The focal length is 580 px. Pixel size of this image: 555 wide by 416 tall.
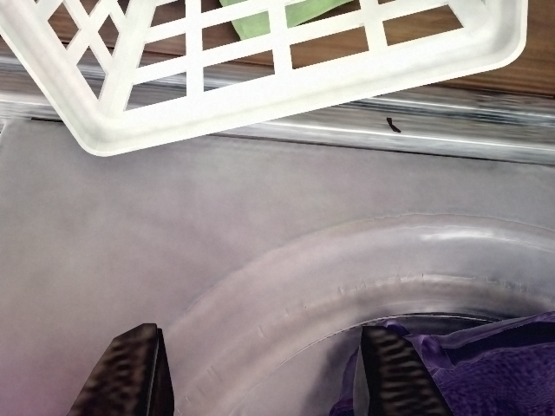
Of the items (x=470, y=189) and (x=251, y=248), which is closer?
(x=251, y=248)

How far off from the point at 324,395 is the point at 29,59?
0.19 m

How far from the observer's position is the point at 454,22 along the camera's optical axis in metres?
0.25

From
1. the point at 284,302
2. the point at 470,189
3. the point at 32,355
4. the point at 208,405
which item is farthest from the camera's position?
the point at 470,189

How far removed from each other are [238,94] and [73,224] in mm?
73

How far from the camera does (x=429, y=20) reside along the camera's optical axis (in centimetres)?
24.9

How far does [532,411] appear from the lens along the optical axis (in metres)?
0.25

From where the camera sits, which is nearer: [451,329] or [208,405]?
[208,405]

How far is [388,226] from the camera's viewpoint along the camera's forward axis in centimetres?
22.3

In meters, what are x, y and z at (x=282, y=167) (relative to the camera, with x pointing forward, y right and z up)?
(0.235, 0.002, 0.016)

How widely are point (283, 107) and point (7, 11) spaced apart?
3.43 inches

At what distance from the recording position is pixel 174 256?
0.20m

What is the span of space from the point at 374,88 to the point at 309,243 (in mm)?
61

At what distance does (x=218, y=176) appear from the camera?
226 mm

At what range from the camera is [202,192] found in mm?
219

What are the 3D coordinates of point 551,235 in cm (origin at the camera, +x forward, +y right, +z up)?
(23.2, 11.0, -1.1)

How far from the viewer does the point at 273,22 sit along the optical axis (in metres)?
0.20
